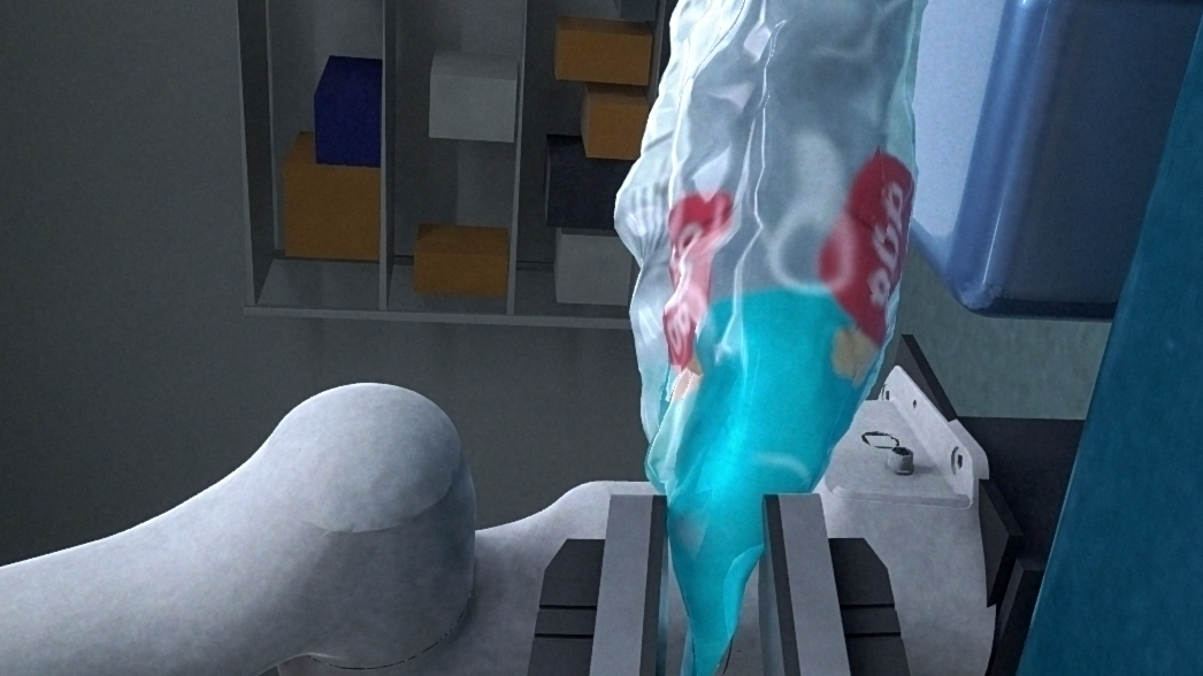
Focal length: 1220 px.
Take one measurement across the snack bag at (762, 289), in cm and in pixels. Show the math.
Real size ≈ 4.3 cm
Endpoints: (640, 272), (896, 308)
Size in pixels = √((896 - 640)² + (308 - 272)²) = 259 px
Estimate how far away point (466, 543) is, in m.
0.618
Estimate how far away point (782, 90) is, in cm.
17.4
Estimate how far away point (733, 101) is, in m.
0.182
